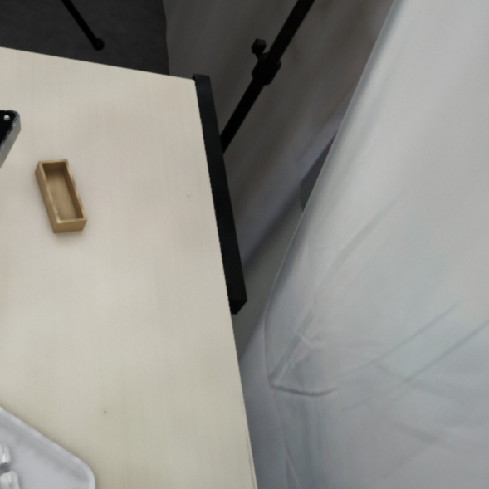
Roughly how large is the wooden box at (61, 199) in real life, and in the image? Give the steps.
Actual size ≈ 12.1 cm
Endpoints: (49, 160), (72, 231)
Size in pixels = √((72 - 49)² + (231 - 160)²) = 75 px
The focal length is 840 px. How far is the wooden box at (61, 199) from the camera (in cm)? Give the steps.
Depth = focal length × actual size / size in pixels = 840 × 12.1 / 75 = 135.5 cm
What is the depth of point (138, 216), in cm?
134.0
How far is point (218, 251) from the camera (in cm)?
135.1
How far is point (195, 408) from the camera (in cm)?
117.4
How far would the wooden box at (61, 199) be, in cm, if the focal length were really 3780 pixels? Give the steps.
Depth = focal length × actual size / size in pixels = 3780 × 12.1 / 75 = 609.8 cm
